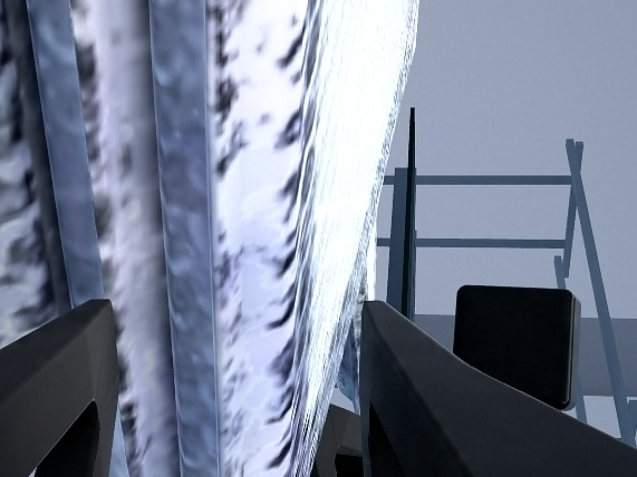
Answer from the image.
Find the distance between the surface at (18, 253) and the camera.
13.9 cm.
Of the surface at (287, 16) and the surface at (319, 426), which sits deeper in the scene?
The surface at (319, 426).
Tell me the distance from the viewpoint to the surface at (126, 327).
14.3 cm.
